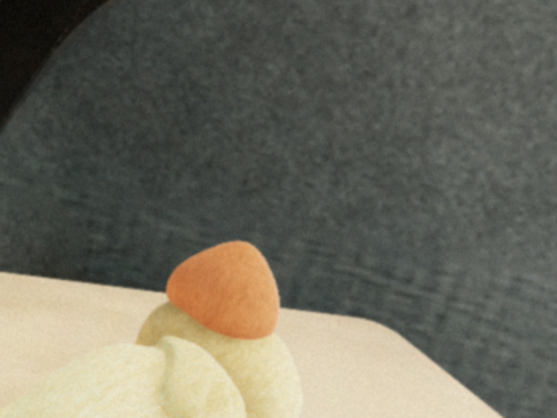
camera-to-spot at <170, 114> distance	13.2 inches
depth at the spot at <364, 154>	12.9 inches
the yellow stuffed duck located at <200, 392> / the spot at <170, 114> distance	9.0 inches
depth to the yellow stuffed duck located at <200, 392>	4.5 inches
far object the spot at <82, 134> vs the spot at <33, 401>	the spot at <82, 134>
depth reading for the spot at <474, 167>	12.7 inches
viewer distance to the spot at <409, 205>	13.0 inches
